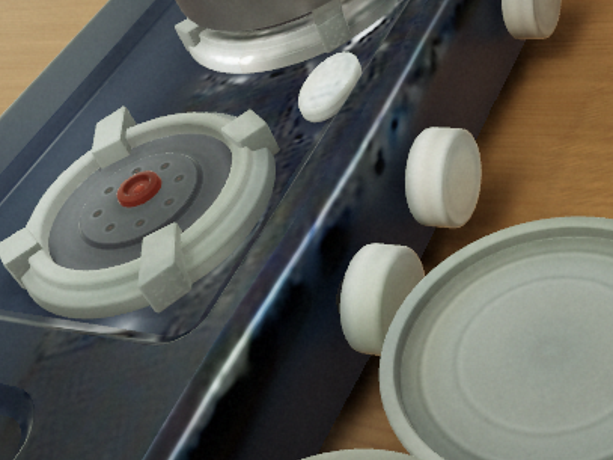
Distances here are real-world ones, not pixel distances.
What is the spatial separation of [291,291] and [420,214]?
0.051 m

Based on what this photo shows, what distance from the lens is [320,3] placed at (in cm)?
29.2

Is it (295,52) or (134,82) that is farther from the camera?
(134,82)

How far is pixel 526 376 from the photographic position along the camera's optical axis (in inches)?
6.84

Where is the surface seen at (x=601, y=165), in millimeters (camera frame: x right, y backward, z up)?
(87, -280, 19)

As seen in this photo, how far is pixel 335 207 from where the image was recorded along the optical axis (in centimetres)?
24.1

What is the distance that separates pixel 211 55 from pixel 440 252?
102 millimetres

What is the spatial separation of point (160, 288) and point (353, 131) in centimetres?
6.6

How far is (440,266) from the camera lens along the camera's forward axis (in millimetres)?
197

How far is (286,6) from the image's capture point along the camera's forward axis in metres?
0.290

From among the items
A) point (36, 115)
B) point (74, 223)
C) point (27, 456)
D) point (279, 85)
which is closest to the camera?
point (27, 456)

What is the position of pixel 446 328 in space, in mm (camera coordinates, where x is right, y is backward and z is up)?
(28, -189, -19)

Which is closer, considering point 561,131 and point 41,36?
point 561,131

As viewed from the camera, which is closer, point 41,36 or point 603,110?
point 603,110

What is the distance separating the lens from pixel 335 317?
24.1cm

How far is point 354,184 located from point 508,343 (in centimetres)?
7.8

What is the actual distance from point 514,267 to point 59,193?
0.147m

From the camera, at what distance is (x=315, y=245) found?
9.24 inches

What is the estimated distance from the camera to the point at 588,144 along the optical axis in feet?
0.945

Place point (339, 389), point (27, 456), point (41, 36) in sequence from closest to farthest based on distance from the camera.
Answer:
point (27, 456)
point (339, 389)
point (41, 36)

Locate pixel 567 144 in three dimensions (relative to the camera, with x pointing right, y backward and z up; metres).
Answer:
(0.080, -0.292, 0.026)

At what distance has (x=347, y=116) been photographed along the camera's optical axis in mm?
263

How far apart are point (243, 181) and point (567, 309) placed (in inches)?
4.02
